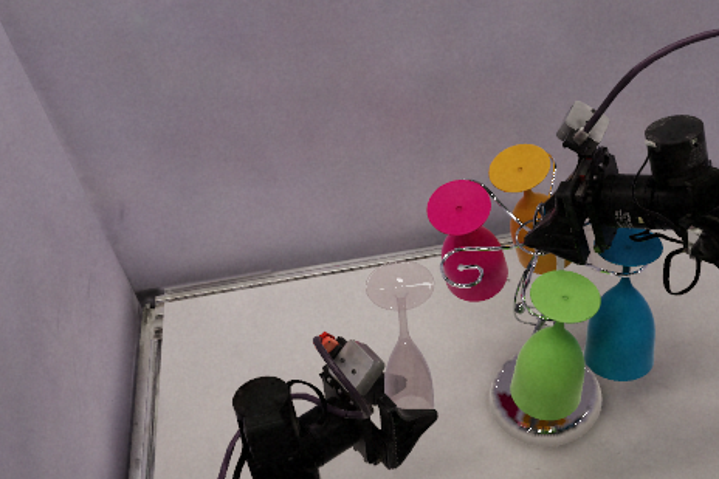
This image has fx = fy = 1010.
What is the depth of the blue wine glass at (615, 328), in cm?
114.4
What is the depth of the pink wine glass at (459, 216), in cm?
117.3
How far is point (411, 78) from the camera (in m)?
1.392
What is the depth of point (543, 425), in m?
1.338
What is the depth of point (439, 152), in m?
1.496
